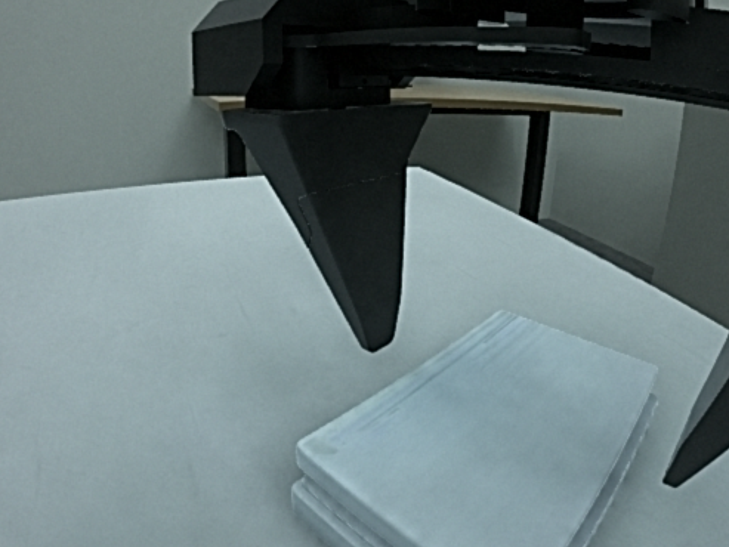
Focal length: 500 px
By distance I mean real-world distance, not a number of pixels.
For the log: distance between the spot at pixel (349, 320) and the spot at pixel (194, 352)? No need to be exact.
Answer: About 7 cm
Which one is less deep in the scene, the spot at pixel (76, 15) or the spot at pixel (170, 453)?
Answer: The spot at pixel (170, 453)
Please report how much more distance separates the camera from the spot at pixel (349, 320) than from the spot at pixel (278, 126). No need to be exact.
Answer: About 3 cm
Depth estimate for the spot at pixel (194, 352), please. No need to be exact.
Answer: About 17 cm
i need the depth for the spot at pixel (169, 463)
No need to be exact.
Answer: About 12 cm
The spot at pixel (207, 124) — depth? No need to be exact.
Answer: About 184 cm
